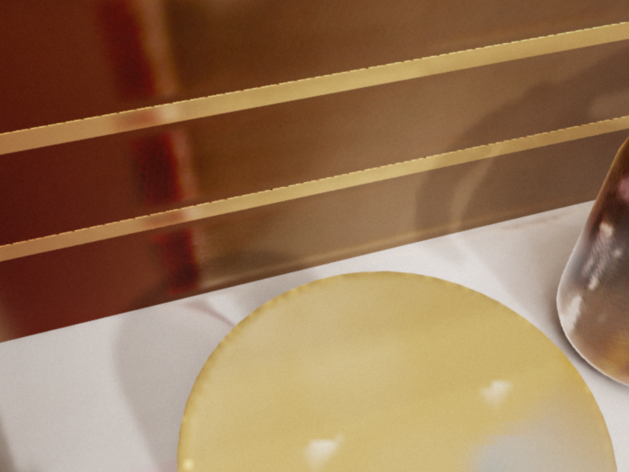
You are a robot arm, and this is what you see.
farther from camera: the surface at (19,91) or the surface at (169,180)?
The surface at (169,180).
Which is the more faraway one, the surface at (206,270) or the surface at (105,173)?
The surface at (206,270).
Along the viewing direction, how far away is the surface at (324,213)?
222 millimeters.
Depth to the surface at (574,281), please.
203 millimeters.
Can you tell how far the surface at (555,75) is from the camera?
211 millimeters.
dist the surface at (555,75) to the surface at (169,180)?
123 millimeters.
